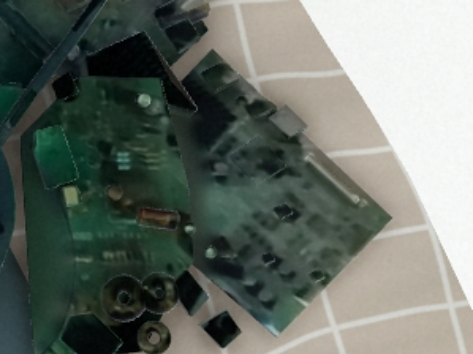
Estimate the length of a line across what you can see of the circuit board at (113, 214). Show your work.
True size ≈ 14.5 cm
Opposite edges: (103, 47), (122, 353)
Size in pixels = sqrt((122 - 103)^2 + (353 - 47)^2) = 307 px
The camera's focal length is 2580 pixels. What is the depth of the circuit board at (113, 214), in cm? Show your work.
Depth = focal length * true size / size in pixels = 2580 * 14.5 / 307 = 121.9 cm
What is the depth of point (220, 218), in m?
1.227
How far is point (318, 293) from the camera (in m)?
1.221
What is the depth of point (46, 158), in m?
1.194
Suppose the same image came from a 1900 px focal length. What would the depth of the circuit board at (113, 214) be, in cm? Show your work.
Depth = focal length * true size / size in pixels = 1900 * 14.5 / 307 = 89.7 cm
